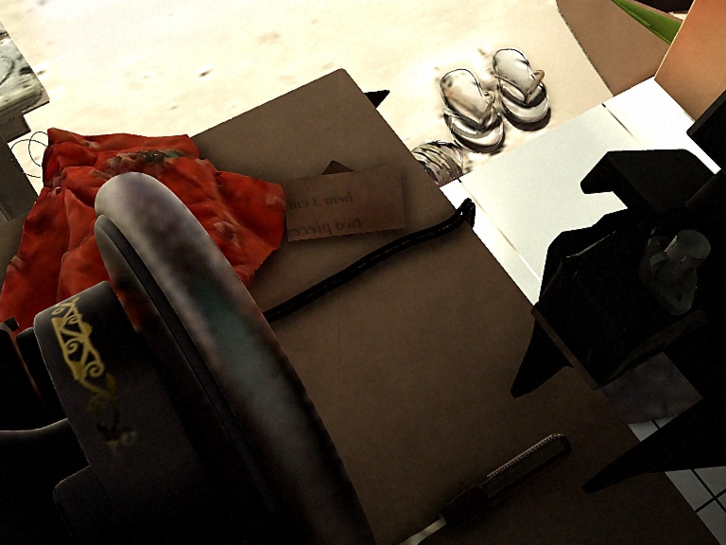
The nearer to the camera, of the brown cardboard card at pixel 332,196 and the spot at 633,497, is the spot at 633,497.
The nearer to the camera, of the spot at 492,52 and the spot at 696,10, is the spot at 696,10.
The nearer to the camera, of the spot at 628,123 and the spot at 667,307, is the spot at 667,307.
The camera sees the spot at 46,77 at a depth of 155 centimeters.
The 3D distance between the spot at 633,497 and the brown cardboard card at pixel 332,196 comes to 20 centimeters.
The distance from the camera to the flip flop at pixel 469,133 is 151 centimeters.
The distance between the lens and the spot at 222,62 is 158 centimeters.
